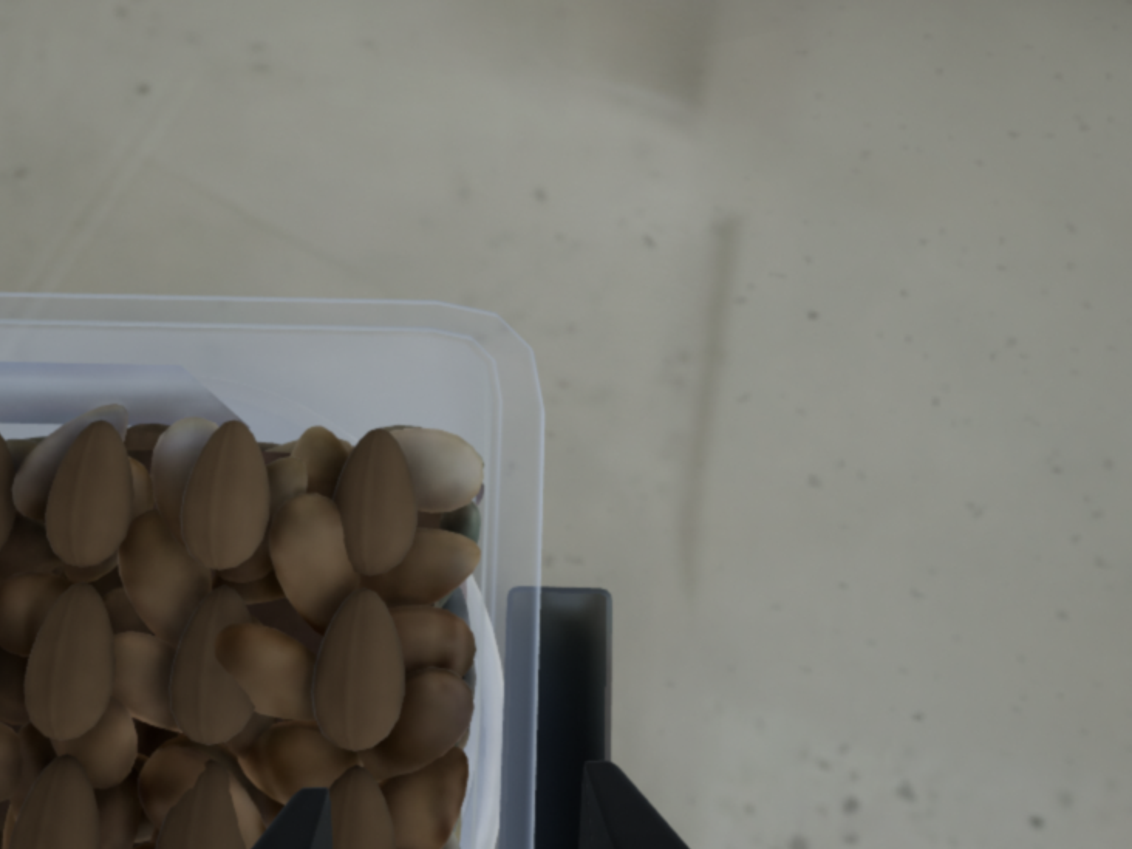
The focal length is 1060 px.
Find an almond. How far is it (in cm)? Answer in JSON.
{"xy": [220, 523], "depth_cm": 16.5}
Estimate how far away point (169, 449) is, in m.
0.176
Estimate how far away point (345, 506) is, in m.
0.170
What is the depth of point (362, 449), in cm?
17.3
